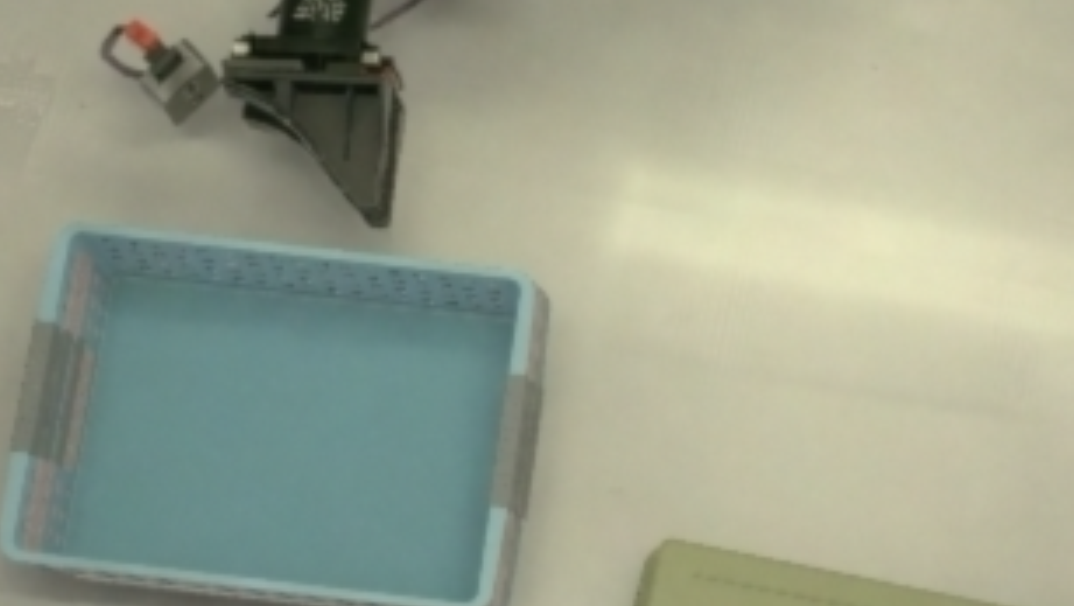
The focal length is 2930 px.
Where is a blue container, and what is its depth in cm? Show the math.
Pixel: (390, 502)
Opposite edges: (21, 387), (520, 445)
Size in the image = √((520 - 21)² + (445 - 387)²) = 502 px
Real size ≈ 30.3 cm
Depth = focal length × real size / size in the image = 2930 × 30.3 / 502 = 176.9 cm
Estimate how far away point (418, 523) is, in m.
1.808
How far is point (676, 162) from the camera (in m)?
1.919
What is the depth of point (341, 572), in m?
1.801
